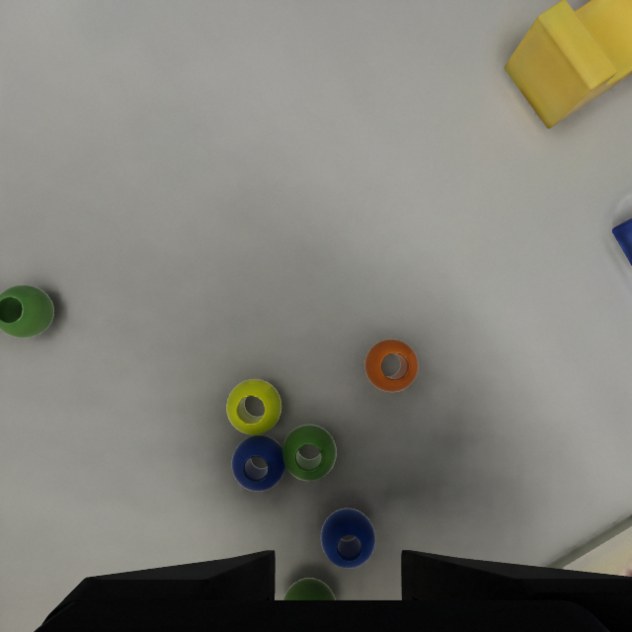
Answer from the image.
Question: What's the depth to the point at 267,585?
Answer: It's 4.3 inches away.

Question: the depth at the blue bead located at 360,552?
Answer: Approximately 5.8 inches.

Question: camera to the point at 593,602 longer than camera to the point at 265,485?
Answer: no

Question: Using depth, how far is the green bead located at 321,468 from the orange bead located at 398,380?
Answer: They're about 1.5 inches apart.

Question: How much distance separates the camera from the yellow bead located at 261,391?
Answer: It's about 6.0 inches away.

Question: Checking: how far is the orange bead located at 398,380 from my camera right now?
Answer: That's 5.9 inches.

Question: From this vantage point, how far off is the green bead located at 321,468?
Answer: Roughly 5.9 inches from the viewpoint.

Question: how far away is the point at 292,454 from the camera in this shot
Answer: Approximately 5.9 inches.

